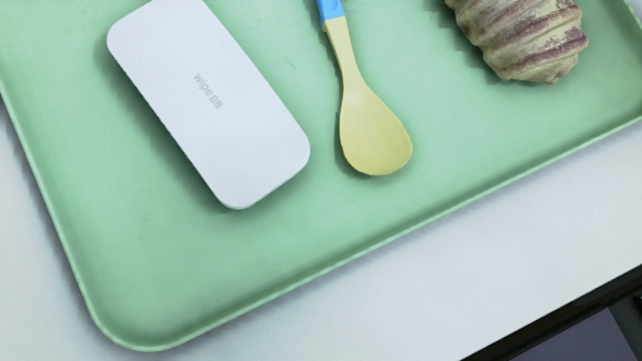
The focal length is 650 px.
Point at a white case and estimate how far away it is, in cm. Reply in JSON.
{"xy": [193, 73], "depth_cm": 35.6}
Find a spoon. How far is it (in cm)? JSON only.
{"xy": [386, 152], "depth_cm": 38.2}
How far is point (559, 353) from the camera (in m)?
0.507
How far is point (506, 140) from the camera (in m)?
0.400
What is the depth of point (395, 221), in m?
0.379
